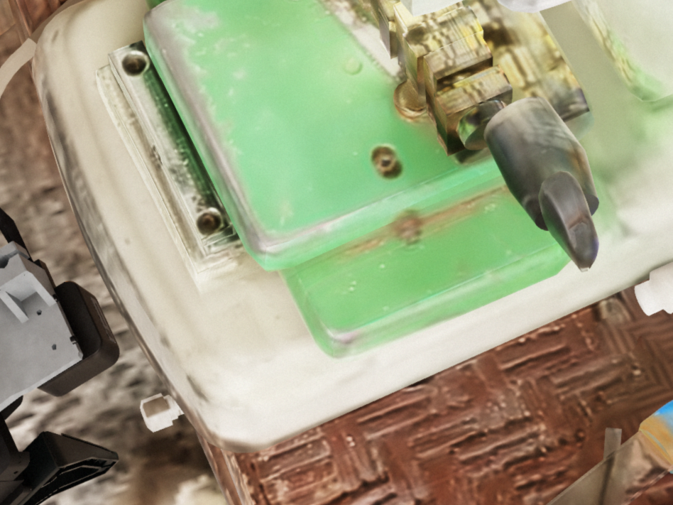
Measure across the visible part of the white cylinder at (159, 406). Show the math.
True size ≈ 1.9 cm
Edges: (155, 394), (167, 426)
Apparent size = sqrt((167 - 155)^2 + (426 - 394)^2) = 34 px
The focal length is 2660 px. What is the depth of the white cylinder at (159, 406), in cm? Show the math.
Distance = focal length * true size / apparent size = 2660 * 1.9 / 34 = 148.6 cm
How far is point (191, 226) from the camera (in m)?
1.019
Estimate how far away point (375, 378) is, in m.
1.032
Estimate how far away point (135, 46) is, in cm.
104.7
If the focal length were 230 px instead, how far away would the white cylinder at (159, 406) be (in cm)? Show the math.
Distance = focal length * true size / apparent size = 230 * 1.9 / 34 = 12.9 cm
